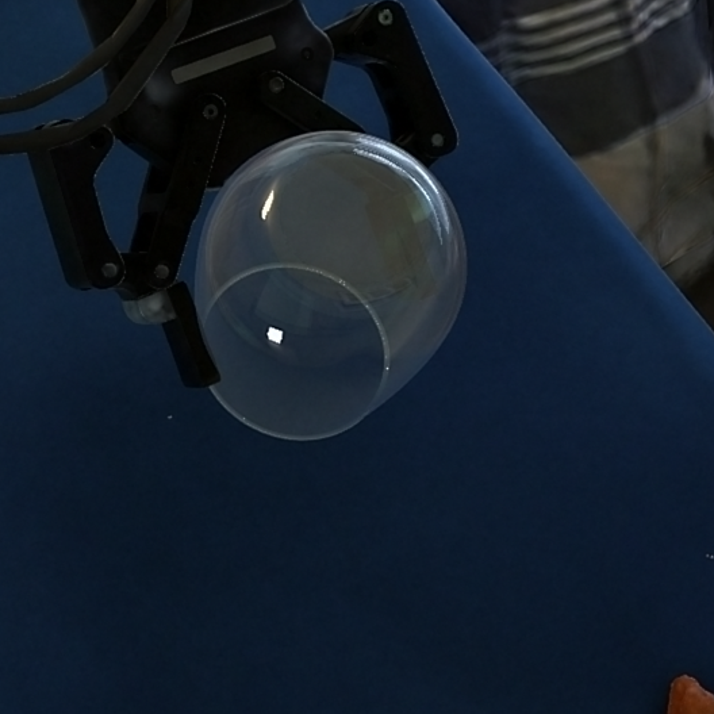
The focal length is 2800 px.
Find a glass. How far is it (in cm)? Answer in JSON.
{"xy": [361, 269], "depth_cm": 90.6}
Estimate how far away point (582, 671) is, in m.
0.964
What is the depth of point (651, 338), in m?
1.069
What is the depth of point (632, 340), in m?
1.069
